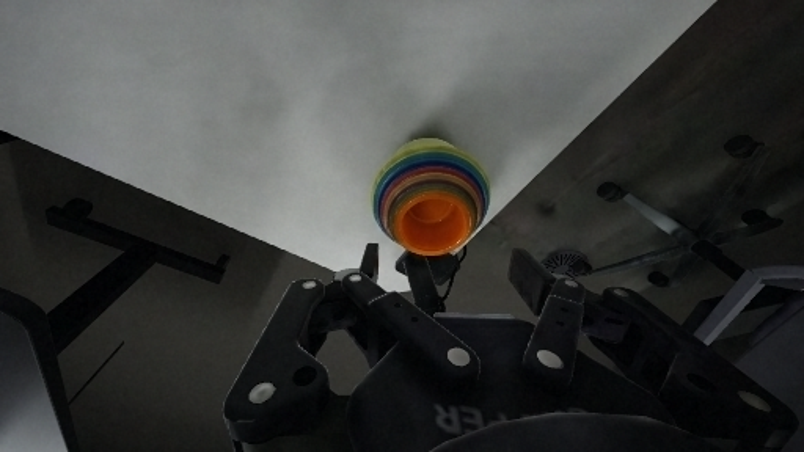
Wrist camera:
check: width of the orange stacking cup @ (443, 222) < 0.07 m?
yes
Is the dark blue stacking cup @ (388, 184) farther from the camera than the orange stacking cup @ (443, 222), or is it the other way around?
the orange stacking cup
